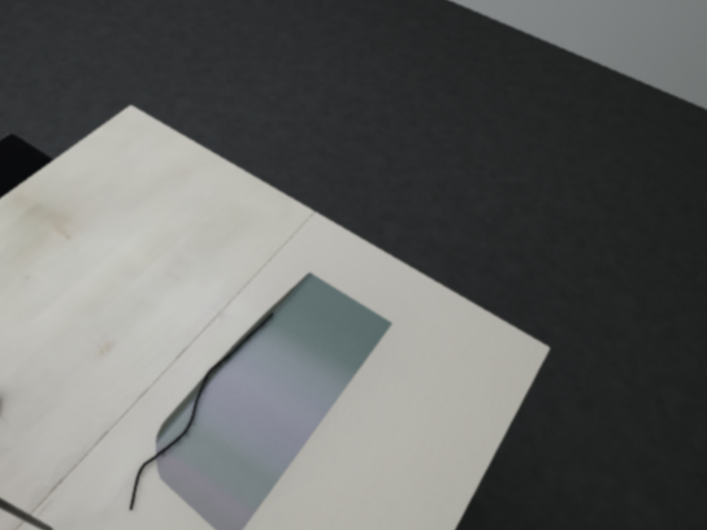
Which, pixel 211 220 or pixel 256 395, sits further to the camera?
pixel 211 220

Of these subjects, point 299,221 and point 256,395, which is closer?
point 256,395

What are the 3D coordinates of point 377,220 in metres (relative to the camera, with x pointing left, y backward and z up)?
(-0.088, -2.409, 0.170)

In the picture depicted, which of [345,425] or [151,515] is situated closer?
[151,515]

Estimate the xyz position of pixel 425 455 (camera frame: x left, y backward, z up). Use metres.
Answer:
(-0.124, -1.127, -0.333)

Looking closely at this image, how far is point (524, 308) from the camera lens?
2.263 metres

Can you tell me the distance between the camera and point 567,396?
208.3 cm

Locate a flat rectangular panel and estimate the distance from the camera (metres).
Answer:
[246,402], 1.132 metres

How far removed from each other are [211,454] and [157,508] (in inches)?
4.73

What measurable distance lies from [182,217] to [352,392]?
537 mm

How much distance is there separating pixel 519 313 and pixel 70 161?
60.49 inches

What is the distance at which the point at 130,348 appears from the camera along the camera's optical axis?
116.0 centimetres

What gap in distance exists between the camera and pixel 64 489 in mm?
1000

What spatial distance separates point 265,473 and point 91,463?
0.293 m

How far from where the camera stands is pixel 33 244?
1.262 m

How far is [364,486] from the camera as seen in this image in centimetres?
107.9

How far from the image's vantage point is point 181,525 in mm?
997

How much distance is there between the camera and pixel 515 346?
128.6 centimetres
